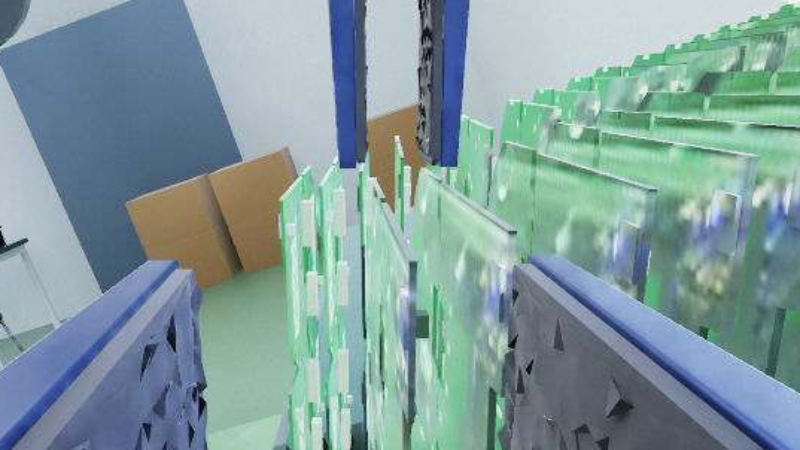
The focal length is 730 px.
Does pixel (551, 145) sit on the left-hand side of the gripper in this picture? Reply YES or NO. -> NO
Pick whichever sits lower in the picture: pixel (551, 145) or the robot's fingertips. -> The robot's fingertips
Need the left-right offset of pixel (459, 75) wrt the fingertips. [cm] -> 2.5 centimetres right
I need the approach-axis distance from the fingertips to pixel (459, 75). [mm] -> Approximately 80 millimetres
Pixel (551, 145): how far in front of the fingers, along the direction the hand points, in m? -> Approximately 0.137 metres
